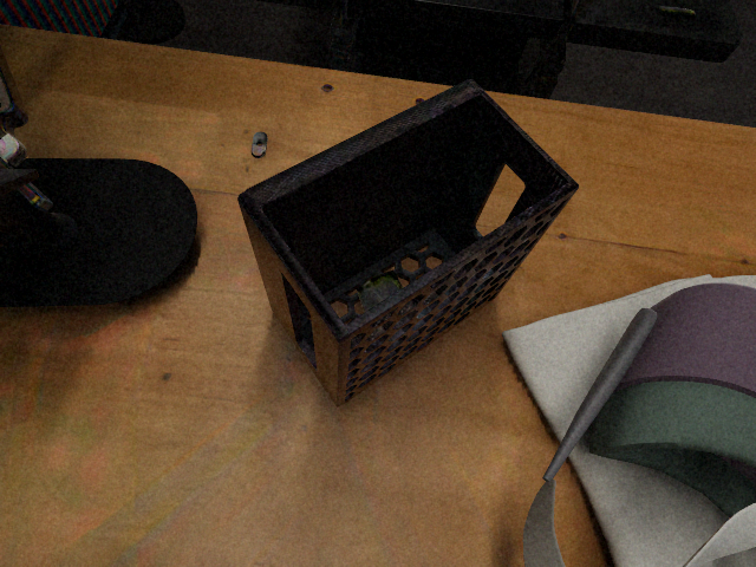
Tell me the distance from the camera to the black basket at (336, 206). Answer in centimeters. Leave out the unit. 24.4
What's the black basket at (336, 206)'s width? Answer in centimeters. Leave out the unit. 16.3
